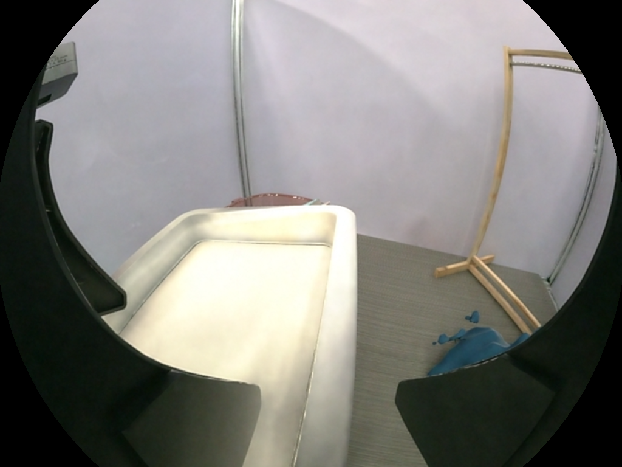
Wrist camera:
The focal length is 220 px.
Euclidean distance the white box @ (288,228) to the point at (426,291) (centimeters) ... 42
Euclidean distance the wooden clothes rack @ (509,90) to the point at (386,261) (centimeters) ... 55
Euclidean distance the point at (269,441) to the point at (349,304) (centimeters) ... 8
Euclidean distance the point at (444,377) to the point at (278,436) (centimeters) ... 8
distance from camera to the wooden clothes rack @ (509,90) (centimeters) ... 26
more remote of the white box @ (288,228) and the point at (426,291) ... point at (426,291)
